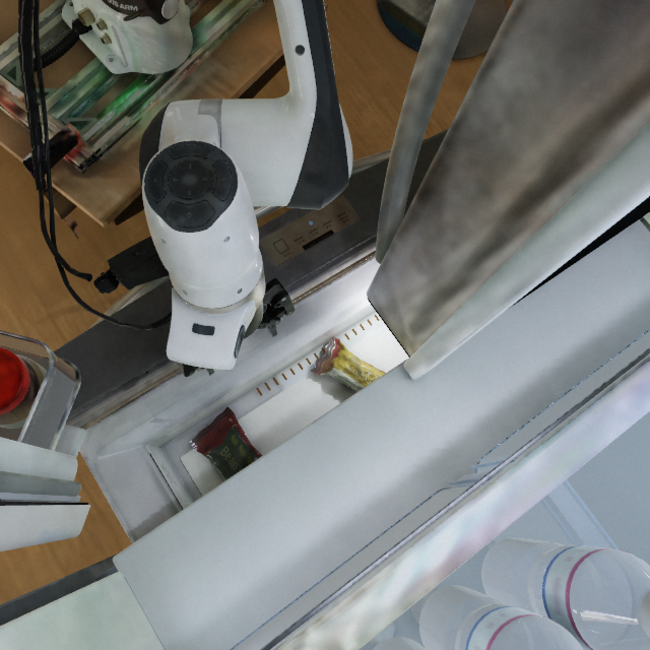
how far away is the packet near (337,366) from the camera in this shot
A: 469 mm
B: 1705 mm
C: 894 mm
C: 894 mm
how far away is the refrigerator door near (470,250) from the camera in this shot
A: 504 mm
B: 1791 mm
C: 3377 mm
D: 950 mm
A: 504 mm
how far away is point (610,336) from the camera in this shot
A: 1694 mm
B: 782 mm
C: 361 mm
B: 782 mm
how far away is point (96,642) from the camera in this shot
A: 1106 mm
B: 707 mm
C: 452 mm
C: 452 mm
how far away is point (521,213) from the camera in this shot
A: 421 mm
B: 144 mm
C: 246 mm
A: 421 mm
